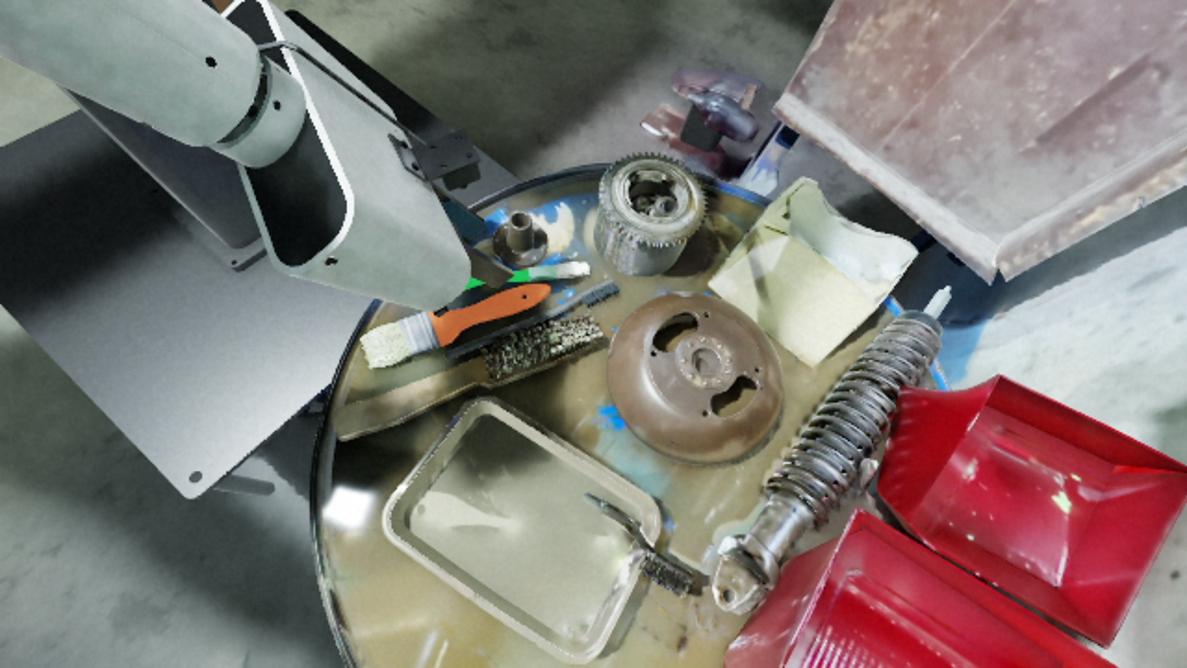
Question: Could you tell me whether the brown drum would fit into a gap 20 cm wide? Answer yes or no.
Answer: yes

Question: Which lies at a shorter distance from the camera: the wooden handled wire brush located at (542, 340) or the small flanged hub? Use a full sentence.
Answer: The nearer to the camera, of the wooden handled wire brush located at (542, 340) and the small flanged hub, is the wooden handled wire brush.

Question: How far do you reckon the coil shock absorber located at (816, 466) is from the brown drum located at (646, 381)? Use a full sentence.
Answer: Between the coil shock absorber located at (816, 466) and the brown drum located at (646, 381), the distance is 15.3 cm.

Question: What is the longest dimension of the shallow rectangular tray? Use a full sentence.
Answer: In the real world, the longest dimension of the shallow rectangular tray is about 17.5 cm.

